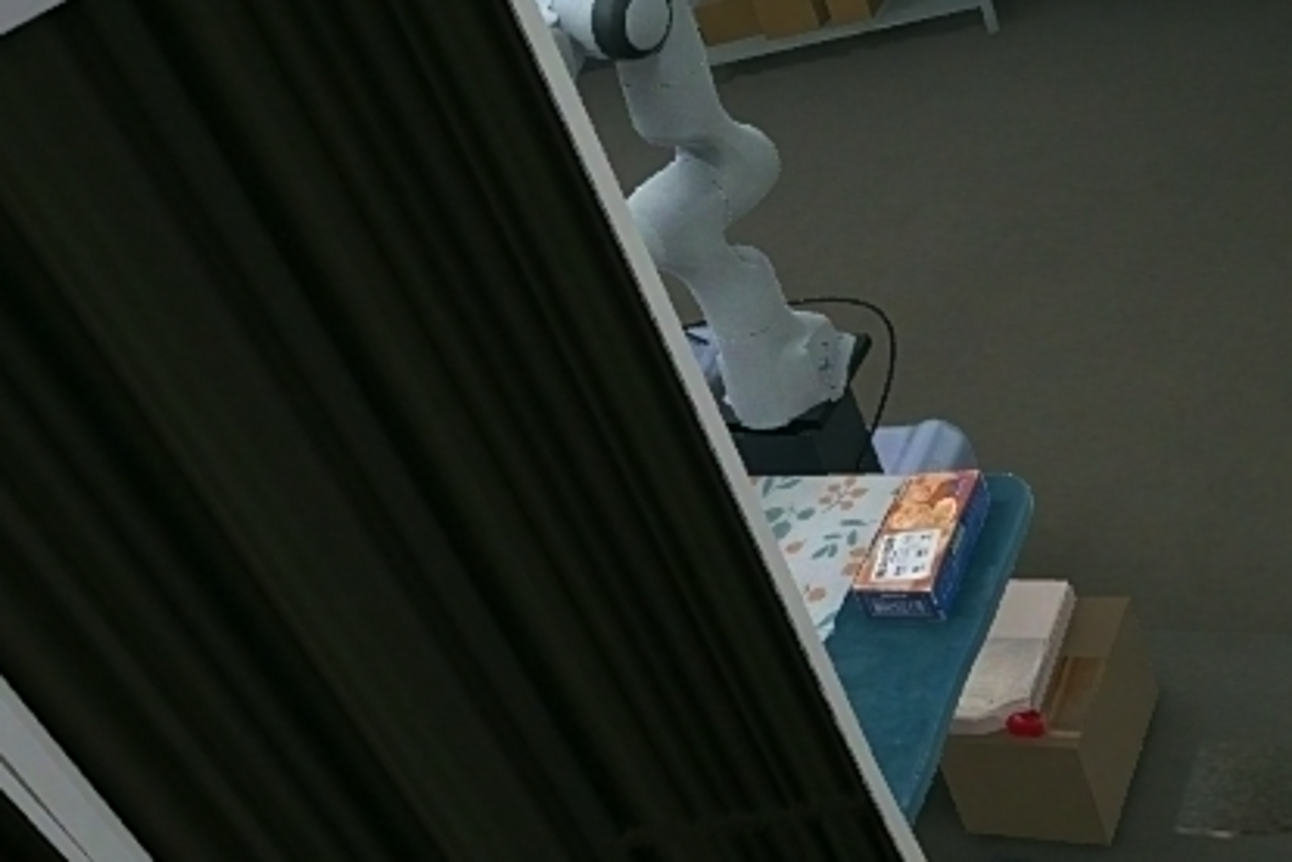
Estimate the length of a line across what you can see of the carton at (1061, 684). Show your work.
Real span ≈ 38.2 cm
Endpoints: (1013, 836), (1089, 597)
Span in pixels = √((1089 − 1013)² + (836 − 597)²) = 251 px
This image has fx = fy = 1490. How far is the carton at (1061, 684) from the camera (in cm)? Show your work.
Distance from the camera = focal length × real span / span in pixels = 1490 × 38.2 / 251 = 226.8 cm
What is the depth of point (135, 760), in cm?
86.1
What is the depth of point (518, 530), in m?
1.002
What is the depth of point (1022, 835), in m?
2.258
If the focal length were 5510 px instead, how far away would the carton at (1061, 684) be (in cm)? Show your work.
Distance from the camera = focal length × real span / span in pixels = 5510 × 38.2 / 251 = 838.6 cm
